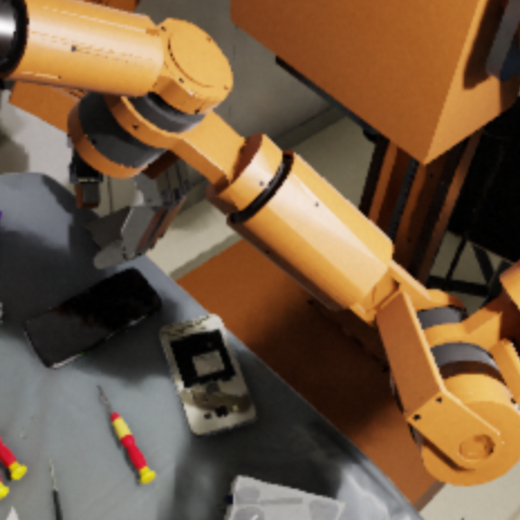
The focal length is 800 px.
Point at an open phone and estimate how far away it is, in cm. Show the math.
Pixel: (198, 373)
Endpoints: (175, 385), (237, 365)
Apparent span = √((237 − 175)² + (385 − 365)²) = 65 px
Physical span ≈ 7.2 cm
Depth = focal length × physical span ÷ apparent span = 800 × 7.2 ÷ 65 = 88.6 cm
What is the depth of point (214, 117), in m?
0.569
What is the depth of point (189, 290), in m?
1.471
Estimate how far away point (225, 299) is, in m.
1.469
